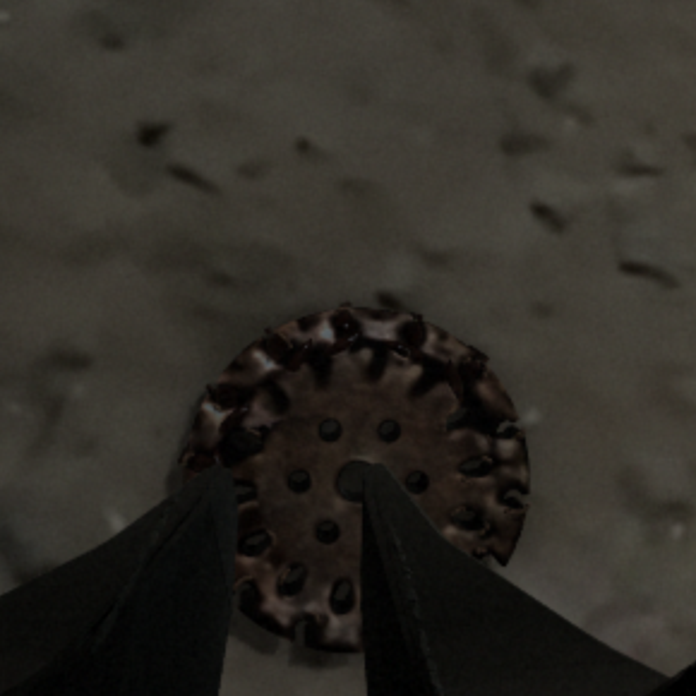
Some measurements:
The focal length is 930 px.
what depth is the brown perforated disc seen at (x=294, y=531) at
31.7 centimeters
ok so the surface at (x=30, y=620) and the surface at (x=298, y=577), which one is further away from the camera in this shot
the surface at (x=298, y=577)
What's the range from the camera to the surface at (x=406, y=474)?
31.8 centimeters
